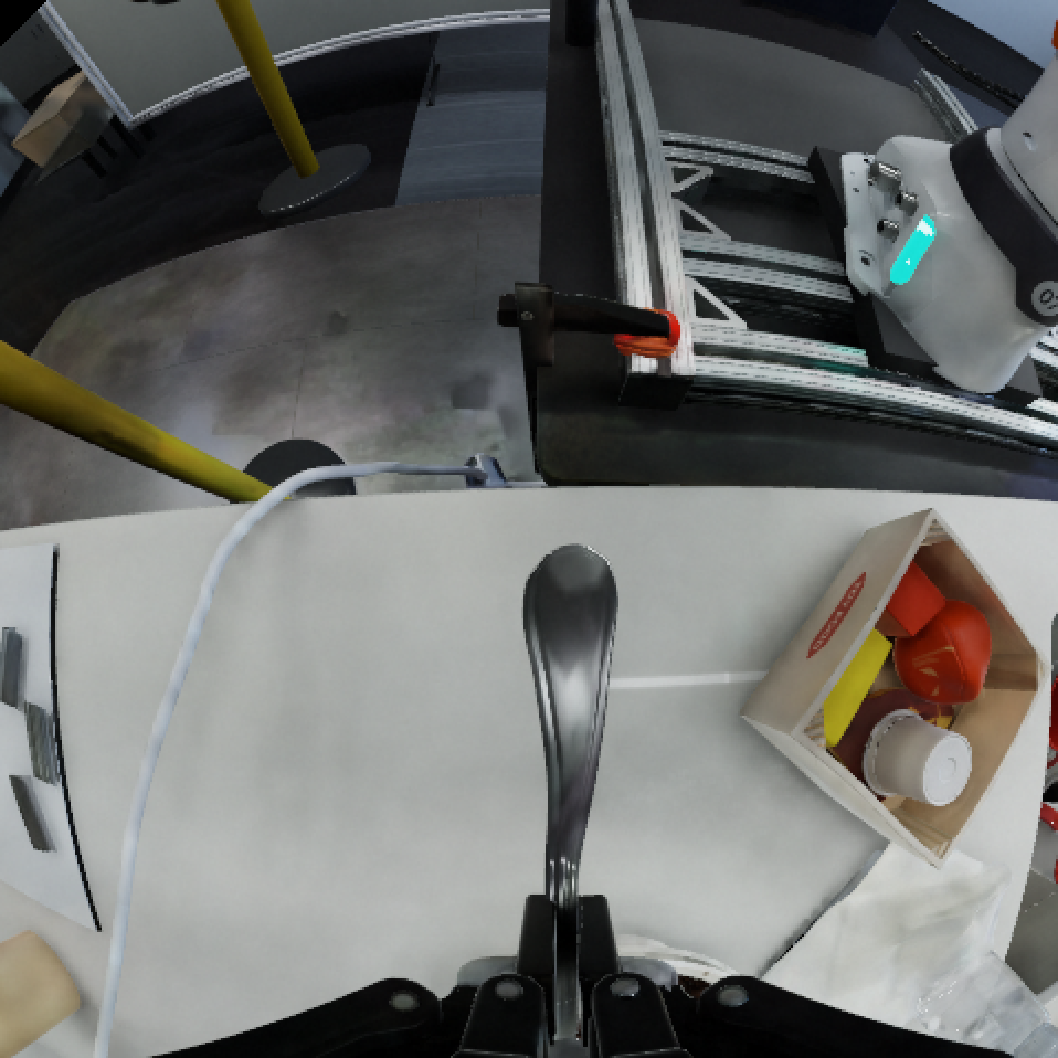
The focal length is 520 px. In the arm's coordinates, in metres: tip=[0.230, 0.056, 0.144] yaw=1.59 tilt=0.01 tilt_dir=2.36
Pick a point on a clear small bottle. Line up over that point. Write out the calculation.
Clear small bottle: pixel (955, 1001)
Going straight down, the gripper lands at: (556, 782)
Error right in the image ≈ 0.272 m
Error up in the image ≈ -0.193 m
Image right, in the arm's axes = (cos(yaw), sin(yaw)) = (cos(1.59), sin(1.59)) = (-0.019, 1.000)
Image up, in the arm's axes = (-sin(yaw), cos(yaw)) = (-1.000, -0.019)
Move = error right × image right + error up × image up = 0.272 × (-0.019, 1.000) + (-0.193) × (-1.000, -0.019) = (0.188, 0.276) m
New position = tip + move = (0.230, 0.056) + (0.188, 0.276) = (0.418, 0.332) m
Distance to move = √(0.188² + 0.276²) = 0.334 m
Lined up before the move (within 0.02 m)? 0.334 ≥ 0.02, so no
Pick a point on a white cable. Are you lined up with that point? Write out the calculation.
White cable: pixel (478, 471)
Going straight down, the gripper lands at: (556, 782)
Error right in the image ≈ -0.068 m
Error up in the image ≈ 0.217 m
Image right, in the arm's axes = (cos(yaw), sin(yaw)) = (cos(1.59), sin(1.59)) = (-0.019, 1.000)
Image up, in the arm's axes = (-sin(yaw), cos(yaw)) = (-1.000, -0.019)
Move = error right × image right + error up × image up = -0.068 × (-0.019, 1.000) + 0.217 × (-1.000, -0.019) = (-0.216, -0.072) m
New position = tip + move = (0.230, 0.056) + (-0.216, -0.072) = (0.014, -0.016) m
Distance to move = √((-0.216)² + (-0.072)²) = 0.228 m
Lined up (within 0.02 m)? 0.228 ≥ 0.02, so no
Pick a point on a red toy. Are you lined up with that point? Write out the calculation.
Red toy: pixel (944, 659)
Going straight down, the gripper lands at: (556, 782)
Error right in the image ≈ 0.194 m
Error up in the image ≈ 0.057 m
Image right, in the arm's axes = (cos(yaw), sin(yaw)) = (cos(1.59), sin(1.59)) = (-0.019, 1.000)
Image up, in the arm's axes = (-sin(yaw), cos(yaw)) = (-1.000, -0.019)
Move = error right × image right + error up × image up = 0.194 × (-0.019, 1.000) + 0.057 × (-1.000, -0.019) = (-0.061, 0.193) m
New position = tip + move = (0.230, 0.056) + (-0.061, 0.193) = (0.169, 0.249) m
Distance to move = √((-0.061)² + 0.193²) = 0.202 m
Lined up (within 0.02 m)? 0.202 ≥ 0.02, so no
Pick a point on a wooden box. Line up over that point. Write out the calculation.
Wooden box: pixel (800, 701)
Going straight down, the gripper lands at: (556, 782)
Error right in the image ≈ 0.105 m
Error up in the image ≈ 0.045 m
Image right, in the arm's axes = (cos(yaw), sin(yaw)) = (cos(1.59), sin(1.59)) = (-0.019, 1.000)
Image up, in the arm's axes = (-sin(yaw), cos(yaw)) = (-1.000, -0.019)
Move = error right × image right + error up × image up = 0.105 × (-0.019, 1.000) + 0.045 × (-1.000, -0.019) = (-0.047, 0.104) m
New position = tip + move = (0.230, 0.056) + (-0.047, 0.104) = (0.183, 0.160) m
Distance to move = √((-0.047)² + 0.104²) = 0.114 m
Lined up before the move (within 0.02 m)? 0.114 ≥ 0.02, so no
